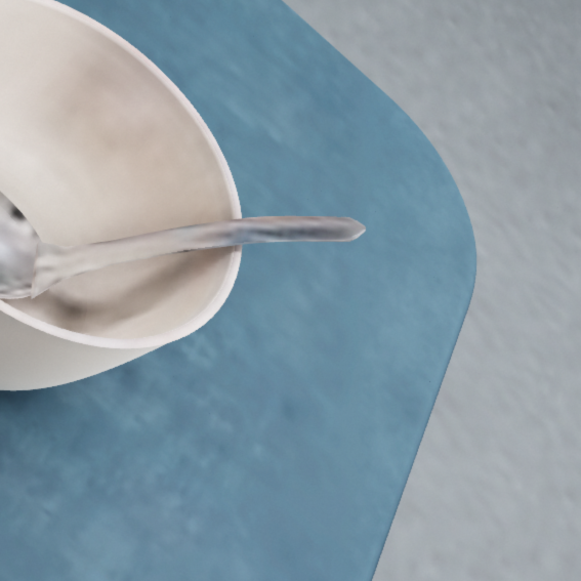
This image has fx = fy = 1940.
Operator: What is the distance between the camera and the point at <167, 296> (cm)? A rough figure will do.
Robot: 54
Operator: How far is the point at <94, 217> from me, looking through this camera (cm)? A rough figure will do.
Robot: 57
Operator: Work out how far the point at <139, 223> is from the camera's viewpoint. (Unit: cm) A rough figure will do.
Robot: 56
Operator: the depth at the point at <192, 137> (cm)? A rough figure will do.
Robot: 56
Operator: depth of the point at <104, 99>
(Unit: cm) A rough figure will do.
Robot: 56
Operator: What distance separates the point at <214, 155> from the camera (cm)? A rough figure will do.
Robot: 55
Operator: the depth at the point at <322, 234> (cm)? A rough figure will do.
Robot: 53
